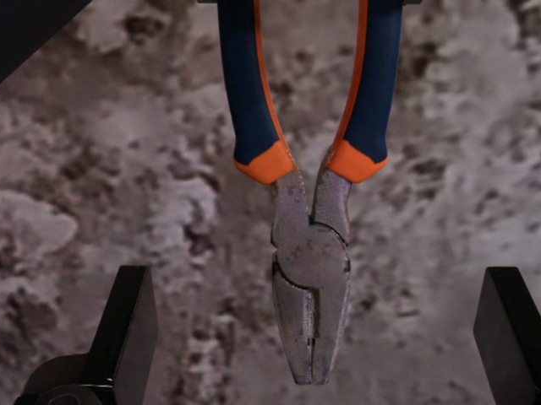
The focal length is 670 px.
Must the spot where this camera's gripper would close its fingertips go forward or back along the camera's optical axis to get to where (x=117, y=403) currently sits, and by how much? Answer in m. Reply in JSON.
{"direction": "back", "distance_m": 0.042}

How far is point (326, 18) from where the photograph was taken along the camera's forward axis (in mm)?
339

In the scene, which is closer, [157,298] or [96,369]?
[96,369]

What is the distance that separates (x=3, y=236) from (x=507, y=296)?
0.298 m

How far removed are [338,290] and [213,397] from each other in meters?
0.185

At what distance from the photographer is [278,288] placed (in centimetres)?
22.9

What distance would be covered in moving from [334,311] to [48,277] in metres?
0.202

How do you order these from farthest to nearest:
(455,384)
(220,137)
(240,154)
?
(455,384) → (220,137) → (240,154)

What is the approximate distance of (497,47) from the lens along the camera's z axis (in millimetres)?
340

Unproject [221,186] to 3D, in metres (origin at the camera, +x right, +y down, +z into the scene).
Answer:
(-0.026, -0.009, 0.359)

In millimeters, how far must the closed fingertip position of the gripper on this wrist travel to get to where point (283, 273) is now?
61

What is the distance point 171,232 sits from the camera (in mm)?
365

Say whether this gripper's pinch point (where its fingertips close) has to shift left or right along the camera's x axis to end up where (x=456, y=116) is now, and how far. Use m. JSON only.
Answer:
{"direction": "right", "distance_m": 0.086}

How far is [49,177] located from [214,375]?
14.3 centimetres

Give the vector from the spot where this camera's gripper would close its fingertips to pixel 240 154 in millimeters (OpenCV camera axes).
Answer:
(-21, -33, 49)

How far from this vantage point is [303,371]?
237 millimetres

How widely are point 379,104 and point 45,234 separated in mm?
226

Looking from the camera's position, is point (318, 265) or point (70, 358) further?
point (318, 265)

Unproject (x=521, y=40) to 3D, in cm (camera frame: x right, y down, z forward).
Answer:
(12.8, -8.3, 33.9)

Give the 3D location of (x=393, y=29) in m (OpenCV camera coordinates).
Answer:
(0.038, -0.053, 0.205)

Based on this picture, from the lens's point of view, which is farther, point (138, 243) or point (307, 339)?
point (138, 243)

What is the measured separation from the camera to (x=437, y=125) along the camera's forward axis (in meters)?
0.349

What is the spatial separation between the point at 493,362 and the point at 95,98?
0.262m

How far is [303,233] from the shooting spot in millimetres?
224

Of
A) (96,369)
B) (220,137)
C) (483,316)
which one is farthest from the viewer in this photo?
(220,137)

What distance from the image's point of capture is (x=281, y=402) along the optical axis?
15.18 inches

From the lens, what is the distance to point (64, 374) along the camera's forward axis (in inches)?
5.07
